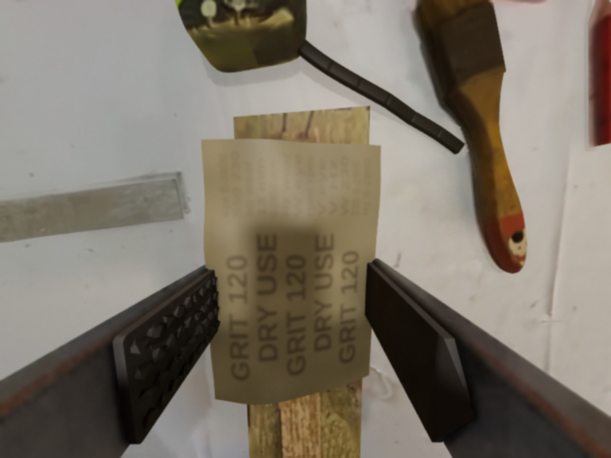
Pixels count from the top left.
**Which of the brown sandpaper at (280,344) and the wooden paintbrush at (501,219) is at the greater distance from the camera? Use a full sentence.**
Of the brown sandpaper at (280,344) and the wooden paintbrush at (501,219), the more distant from the viewpoint is the wooden paintbrush.

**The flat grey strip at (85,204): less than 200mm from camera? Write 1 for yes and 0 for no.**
1

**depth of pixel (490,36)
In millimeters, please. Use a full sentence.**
From where the picture was taken, pixel (490,36) is about 108mm away.

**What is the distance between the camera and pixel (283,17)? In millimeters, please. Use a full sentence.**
From where the picture was taken, pixel (283,17) is about 89mm away.

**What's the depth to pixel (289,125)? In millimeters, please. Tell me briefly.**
Looking through the camera, pixel (289,125) is about 92mm away.

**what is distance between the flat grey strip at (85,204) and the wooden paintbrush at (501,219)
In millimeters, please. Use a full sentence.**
Measured point to point, the flat grey strip at (85,204) and the wooden paintbrush at (501,219) are 274mm apart.

